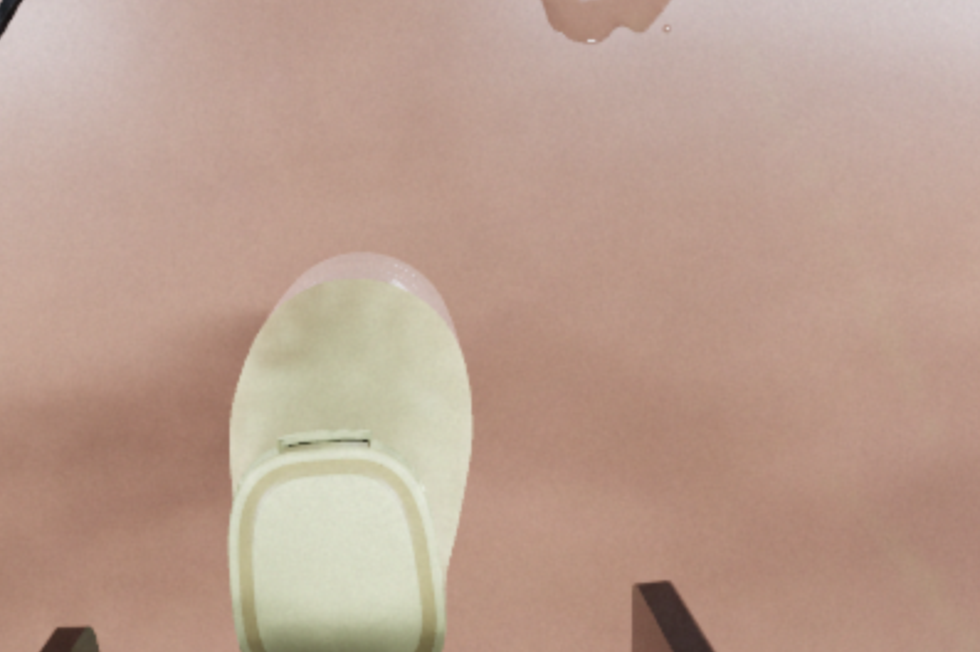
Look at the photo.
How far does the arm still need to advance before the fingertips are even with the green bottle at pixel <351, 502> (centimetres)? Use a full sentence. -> Depth-wise, along the approach, the green bottle at pixel <351, 502> lies in front of the fingers by 1.7 centimetres.
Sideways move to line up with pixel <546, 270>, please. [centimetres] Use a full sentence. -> The lateral move that lines the hand up with pixel <546, 270> is 6.6 centimetres right.
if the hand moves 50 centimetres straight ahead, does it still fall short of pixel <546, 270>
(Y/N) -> N
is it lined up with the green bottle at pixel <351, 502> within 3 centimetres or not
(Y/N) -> Y
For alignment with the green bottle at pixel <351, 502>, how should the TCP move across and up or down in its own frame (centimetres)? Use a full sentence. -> To line the gripper up with the green bottle at pixel <351, 502> in its own frame, it should move 0.3 centimetres left and 1.7 centimetres up.
